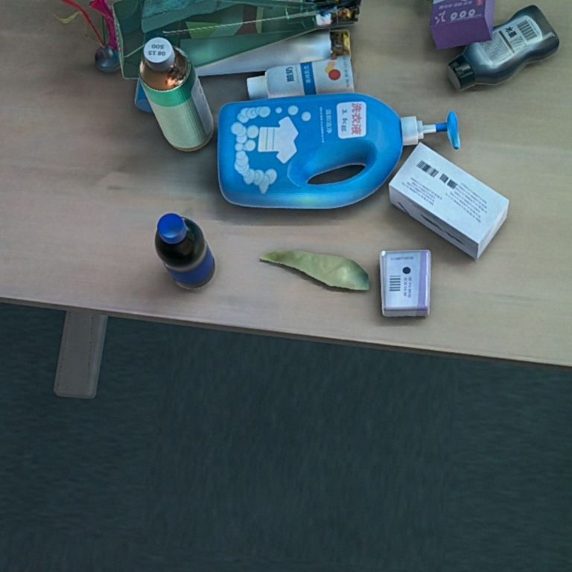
### Tell me the distance from the viewpoint to the colourful decoration @ (109, 60). (Unit: metres)
1.66 meters

### Estimate how far from the lens the white box @ (432, 195) is. (Unit: metres)
1.51 meters

### What's the camera depth reading for pixel (80, 317)? (Unit: metres)
2.28 meters

### Camera-to-pixel (569, 154) range? (Unit: metres)
1.57 meters

### How far from the dark bottle @ (191, 256) is pixel (569, 154)? (Unit: metres)
0.47 meters

### camera to the blue pump bottle @ (282, 152) distance pls
(Unit: metres)
1.54 meters

### what depth is the dark bottle @ (191, 256) at
(Unit: metres)
1.47 meters

### distance from camera to pixel (532, 325)? (Unit: metres)
1.51 meters

